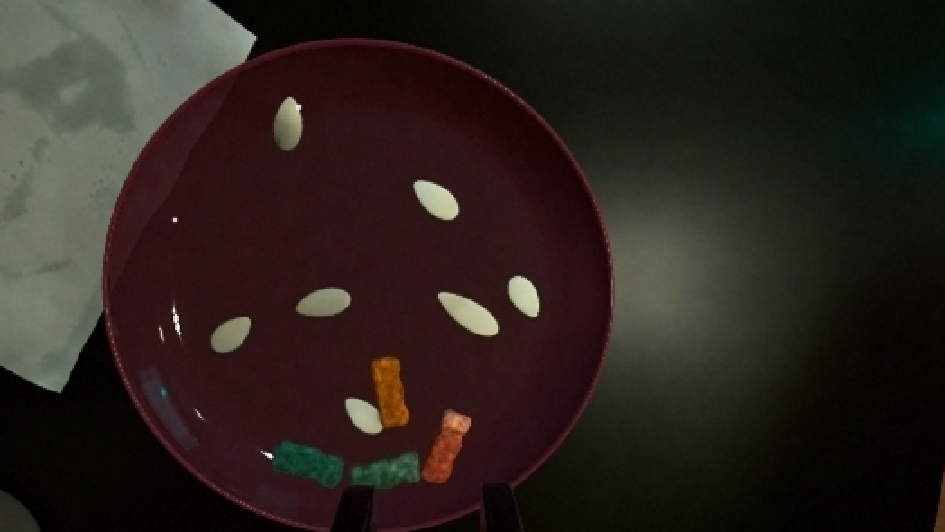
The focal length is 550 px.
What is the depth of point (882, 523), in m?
0.256
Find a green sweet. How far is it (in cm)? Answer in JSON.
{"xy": [408, 467], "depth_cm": 22.9}
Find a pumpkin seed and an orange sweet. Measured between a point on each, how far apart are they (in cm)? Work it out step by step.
Pumpkin seed: at (325, 300), depth: about 21.8 cm
Orange sweet: at (385, 386), depth: about 22.3 cm
Difference in the image plane: about 4.2 cm
Depth difference = 22.3 - 21.8 = 0.5 cm
Total distance = sqrt(difference in the image plane^2 + depth difference^2) = sqrt(4.2^2 + 0.5^2) = 4.2 cm
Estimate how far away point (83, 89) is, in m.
0.202
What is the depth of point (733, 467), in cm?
24.7
